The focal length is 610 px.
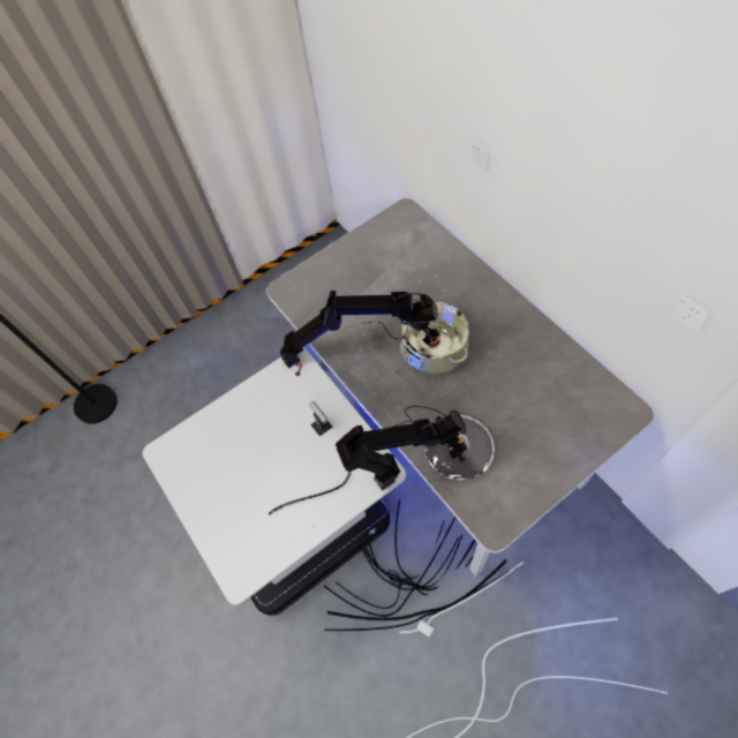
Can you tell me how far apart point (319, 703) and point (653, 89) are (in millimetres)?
2421

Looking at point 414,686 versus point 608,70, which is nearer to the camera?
point 608,70

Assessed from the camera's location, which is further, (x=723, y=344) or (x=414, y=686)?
(x=414, y=686)

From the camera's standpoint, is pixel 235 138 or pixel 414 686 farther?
pixel 235 138

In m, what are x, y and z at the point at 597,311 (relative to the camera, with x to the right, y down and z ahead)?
(0.786, -0.196, 2.098)

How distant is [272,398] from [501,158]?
1.171m

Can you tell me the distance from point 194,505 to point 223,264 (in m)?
1.567

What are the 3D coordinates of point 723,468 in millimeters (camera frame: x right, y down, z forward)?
(1166, 328, 2010)

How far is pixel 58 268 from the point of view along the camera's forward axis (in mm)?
2670

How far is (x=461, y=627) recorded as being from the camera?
8.412ft

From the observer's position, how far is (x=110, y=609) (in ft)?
8.910

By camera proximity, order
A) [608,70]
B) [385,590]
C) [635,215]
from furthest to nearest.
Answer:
1. [385,590]
2. [635,215]
3. [608,70]

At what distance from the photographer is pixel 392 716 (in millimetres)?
2429

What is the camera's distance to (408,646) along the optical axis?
2547 millimetres

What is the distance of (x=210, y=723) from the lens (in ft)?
8.102

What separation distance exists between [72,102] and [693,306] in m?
2.202

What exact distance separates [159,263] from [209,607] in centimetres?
162.2

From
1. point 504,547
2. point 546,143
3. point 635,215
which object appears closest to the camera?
point 635,215

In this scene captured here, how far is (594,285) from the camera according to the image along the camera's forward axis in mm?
2029

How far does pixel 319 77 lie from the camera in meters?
2.778

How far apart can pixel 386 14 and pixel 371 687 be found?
2540 millimetres

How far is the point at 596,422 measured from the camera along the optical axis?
2.148m

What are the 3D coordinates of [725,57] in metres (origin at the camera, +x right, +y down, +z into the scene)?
(0.727, -0.635, 1.245)
